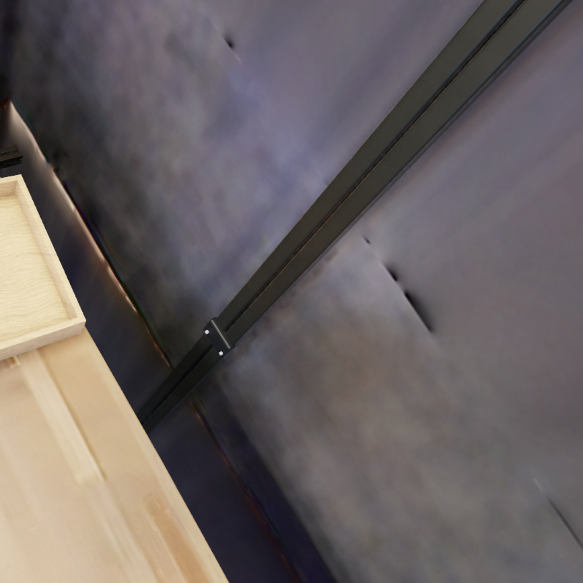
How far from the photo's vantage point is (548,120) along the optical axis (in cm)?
48.8

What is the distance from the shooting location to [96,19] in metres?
0.88

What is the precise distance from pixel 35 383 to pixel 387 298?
1.424ft

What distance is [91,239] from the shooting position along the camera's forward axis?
1.17 meters

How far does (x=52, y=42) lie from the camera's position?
1004mm

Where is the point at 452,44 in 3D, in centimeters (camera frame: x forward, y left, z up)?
(47.7, -11.9, 18.4)

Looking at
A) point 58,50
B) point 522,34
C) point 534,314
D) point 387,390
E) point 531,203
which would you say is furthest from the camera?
point 58,50

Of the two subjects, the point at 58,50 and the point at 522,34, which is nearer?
the point at 522,34

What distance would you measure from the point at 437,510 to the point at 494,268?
0.33m

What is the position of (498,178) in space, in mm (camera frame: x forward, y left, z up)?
(538, -169, 94)

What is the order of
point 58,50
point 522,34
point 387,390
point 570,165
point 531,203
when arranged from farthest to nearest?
point 58,50
point 387,390
point 531,203
point 570,165
point 522,34

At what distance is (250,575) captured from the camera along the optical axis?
121.4 centimetres

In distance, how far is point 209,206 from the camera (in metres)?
0.86

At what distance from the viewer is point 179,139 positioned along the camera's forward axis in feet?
2.75

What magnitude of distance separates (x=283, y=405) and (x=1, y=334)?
0.38 meters

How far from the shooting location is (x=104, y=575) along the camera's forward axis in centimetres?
72.8

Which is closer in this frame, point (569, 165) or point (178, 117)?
point (569, 165)

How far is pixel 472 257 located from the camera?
0.59 m

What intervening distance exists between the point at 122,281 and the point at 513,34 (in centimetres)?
84.3

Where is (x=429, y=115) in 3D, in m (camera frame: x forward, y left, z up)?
(0.516, -0.110, 0.141)

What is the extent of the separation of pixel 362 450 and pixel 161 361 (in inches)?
18.18

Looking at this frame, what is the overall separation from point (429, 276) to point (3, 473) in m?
0.51

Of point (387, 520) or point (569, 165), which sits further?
point (387, 520)
